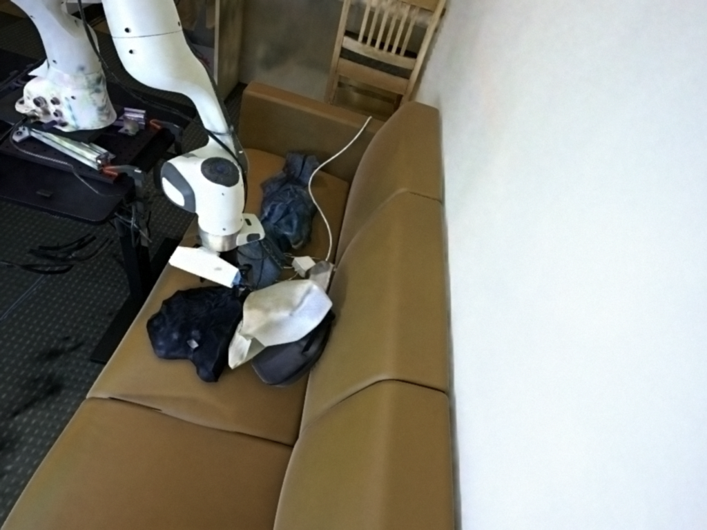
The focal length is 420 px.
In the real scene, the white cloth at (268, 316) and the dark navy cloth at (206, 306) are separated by 25.0 cm, point to point.
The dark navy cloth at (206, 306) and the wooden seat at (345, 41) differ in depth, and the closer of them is the dark navy cloth.
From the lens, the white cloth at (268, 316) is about 99.4 cm away.
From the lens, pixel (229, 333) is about 106.8 cm away.
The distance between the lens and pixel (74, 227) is 185.2 cm.
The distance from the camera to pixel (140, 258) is 148.5 cm.
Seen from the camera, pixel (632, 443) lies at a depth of 38.6 cm.
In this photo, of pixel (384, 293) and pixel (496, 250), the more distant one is pixel (384, 293).
